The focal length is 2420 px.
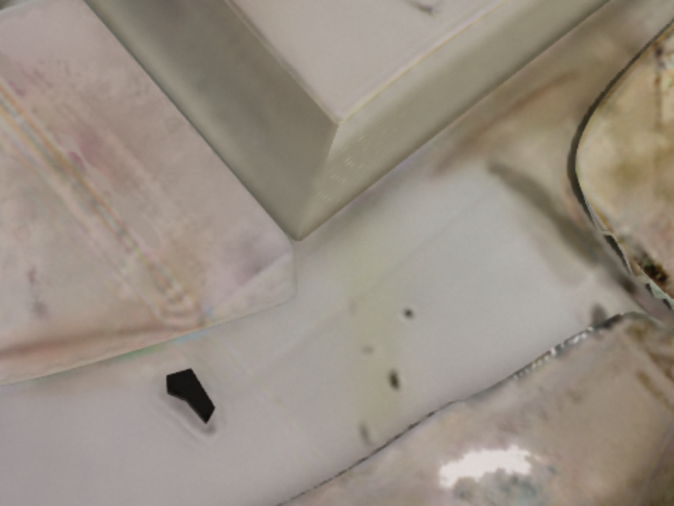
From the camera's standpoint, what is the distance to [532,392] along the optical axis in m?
0.697

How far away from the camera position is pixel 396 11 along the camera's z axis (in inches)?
24.48

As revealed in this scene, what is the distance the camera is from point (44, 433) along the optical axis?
68.3 cm

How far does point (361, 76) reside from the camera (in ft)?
2.019

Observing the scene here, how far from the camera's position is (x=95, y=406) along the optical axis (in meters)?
0.687

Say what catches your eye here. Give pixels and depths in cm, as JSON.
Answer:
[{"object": "flat pale packet", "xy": [99, 169], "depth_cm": 70.5}]

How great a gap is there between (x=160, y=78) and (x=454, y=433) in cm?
13.6

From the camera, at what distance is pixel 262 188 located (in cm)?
69.8

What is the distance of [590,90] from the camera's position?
732 mm

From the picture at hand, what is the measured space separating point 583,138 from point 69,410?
170mm

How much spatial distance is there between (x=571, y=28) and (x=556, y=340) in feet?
0.318

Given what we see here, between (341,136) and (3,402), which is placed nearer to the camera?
(341,136)

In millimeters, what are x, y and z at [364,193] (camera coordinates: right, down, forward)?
(8, -17, 715)

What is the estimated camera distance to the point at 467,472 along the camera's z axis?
67.9 centimetres

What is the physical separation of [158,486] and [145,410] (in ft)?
0.074

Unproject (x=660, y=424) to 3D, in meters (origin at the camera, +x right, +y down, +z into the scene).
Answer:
(0.094, 0.050, 0.700)
